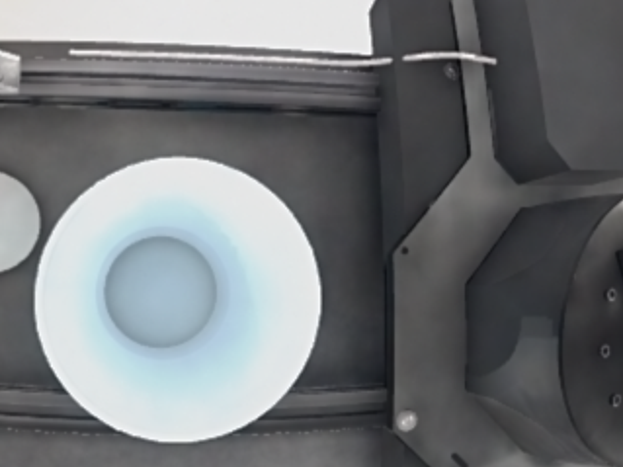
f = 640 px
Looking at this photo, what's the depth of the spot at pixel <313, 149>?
34.1 centimeters
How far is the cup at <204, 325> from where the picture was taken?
31.4 centimeters
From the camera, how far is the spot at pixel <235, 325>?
28.3 centimeters
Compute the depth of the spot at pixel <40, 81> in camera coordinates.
28.7 centimeters
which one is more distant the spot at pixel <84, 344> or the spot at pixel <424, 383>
the spot at pixel <424, 383>
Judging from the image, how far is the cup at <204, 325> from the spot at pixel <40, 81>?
14.8 centimeters
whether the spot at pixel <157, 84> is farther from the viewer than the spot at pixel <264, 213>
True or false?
true
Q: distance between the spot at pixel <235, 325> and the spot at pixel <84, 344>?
7.3 centimeters
